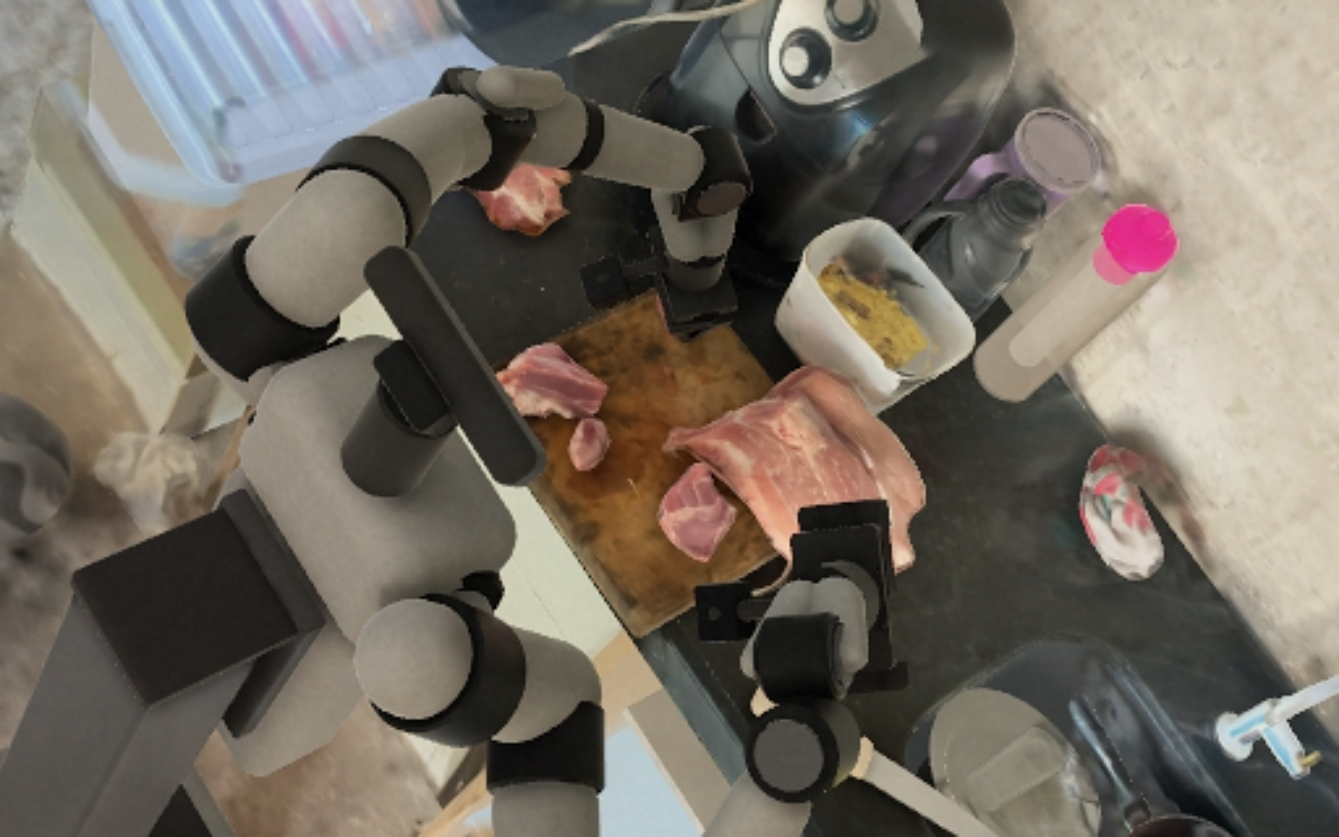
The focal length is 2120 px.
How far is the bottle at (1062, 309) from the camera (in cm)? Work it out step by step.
Real size ≈ 7.4 cm
Edge pixels: (1041, 288), (1091, 339)
Apparent size = √((1091 - 1041)² + (339 - 288)²) = 71 px
Depth = focal length × real size / apparent size = 2120 × 7.4 / 71 = 221.0 cm
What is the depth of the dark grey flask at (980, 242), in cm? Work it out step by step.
Real size ≈ 11.3 cm
Edge pixels: (939, 201), (1017, 279)
Apparent size = √((1017 - 939)² + (279 - 201)²) = 110 px
Depth = focal length × real size / apparent size = 2120 × 11.3 / 110 = 217.8 cm
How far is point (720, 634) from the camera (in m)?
1.512
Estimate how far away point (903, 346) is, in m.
2.165
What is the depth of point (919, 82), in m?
2.046
